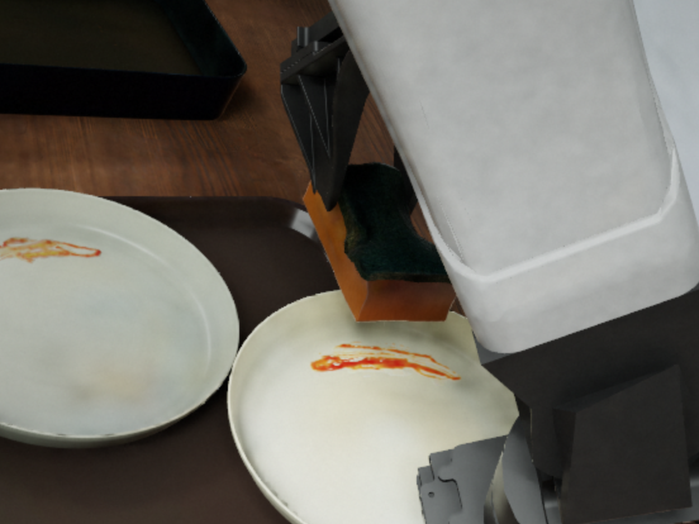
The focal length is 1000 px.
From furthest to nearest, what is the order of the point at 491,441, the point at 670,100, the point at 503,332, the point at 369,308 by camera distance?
1. the point at 670,100
2. the point at 369,308
3. the point at 491,441
4. the point at 503,332

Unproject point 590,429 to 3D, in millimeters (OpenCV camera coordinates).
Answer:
(59, 41, 242)

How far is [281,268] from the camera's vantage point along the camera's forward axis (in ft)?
2.116

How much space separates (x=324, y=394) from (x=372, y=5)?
0.397 meters

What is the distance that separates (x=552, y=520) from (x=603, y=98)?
145mm

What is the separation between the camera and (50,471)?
0.470m

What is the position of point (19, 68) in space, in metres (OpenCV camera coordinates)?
(-0.212, -0.124, 0.644)

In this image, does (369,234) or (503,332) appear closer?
(503,332)

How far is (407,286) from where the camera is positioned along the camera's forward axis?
0.491 metres

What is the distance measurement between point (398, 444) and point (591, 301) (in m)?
0.336

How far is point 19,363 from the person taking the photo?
1.666 ft

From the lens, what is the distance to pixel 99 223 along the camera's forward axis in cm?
60.1

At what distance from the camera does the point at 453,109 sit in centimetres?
19.7

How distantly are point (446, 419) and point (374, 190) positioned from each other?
0.139 metres

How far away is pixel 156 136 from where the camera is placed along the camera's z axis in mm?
715

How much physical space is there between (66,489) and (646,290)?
0.331 meters

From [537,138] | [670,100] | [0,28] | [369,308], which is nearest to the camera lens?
[537,138]

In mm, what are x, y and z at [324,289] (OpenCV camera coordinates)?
(-16, 18, 644)

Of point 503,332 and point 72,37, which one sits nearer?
point 503,332

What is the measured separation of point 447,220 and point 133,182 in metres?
0.482

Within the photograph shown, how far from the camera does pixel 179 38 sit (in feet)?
2.682

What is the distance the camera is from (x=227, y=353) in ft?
1.792

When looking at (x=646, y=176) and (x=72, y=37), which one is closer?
(x=646, y=176)
